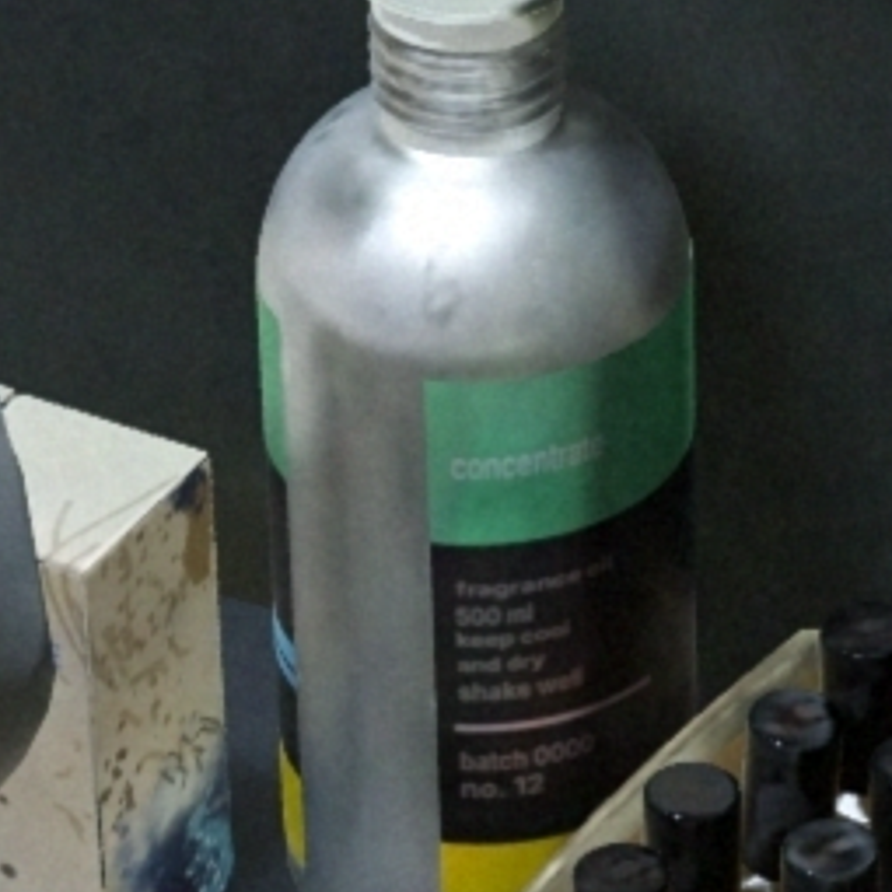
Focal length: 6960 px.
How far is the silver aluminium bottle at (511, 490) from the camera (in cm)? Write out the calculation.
Real size ≈ 7.0 cm
Opposite edges: (266, 496), (695, 486)
Size in pixels = √((695 − 266)² + (496 − 486)²) = 429 px
Depth = focal length × real size / size in pixels = 6960 × 7.0 / 429 = 113.6 cm
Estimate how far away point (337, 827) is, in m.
1.161
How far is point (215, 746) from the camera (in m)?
1.170
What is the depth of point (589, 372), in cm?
110.6
